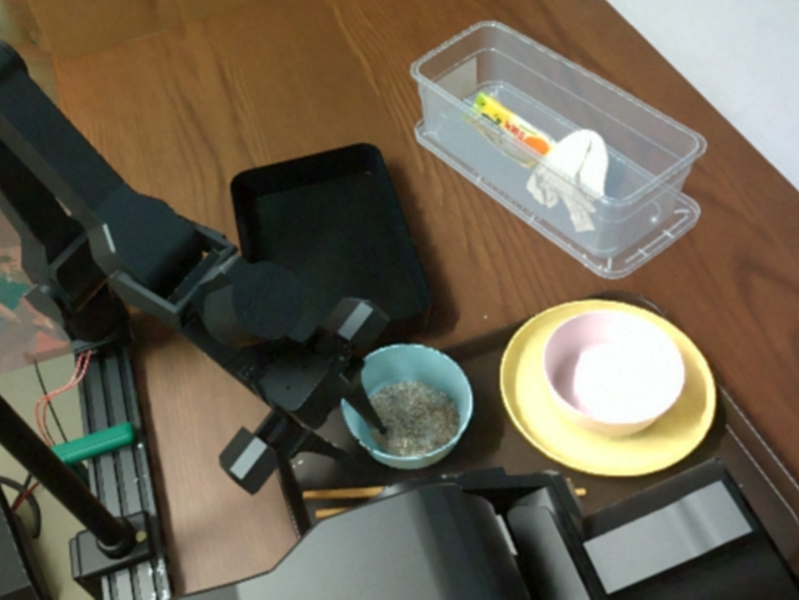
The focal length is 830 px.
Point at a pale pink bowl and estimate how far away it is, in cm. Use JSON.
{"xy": [628, 386], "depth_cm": 77.3}
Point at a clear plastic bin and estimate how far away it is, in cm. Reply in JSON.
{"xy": [496, 49], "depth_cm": 101.4}
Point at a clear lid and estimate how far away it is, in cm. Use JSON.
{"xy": [632, 253], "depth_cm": 87.1}
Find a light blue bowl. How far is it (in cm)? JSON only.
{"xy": [417, 364], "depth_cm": 80.5}
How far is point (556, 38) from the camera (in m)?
1.123
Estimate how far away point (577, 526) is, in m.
0.303
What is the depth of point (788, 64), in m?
0.847
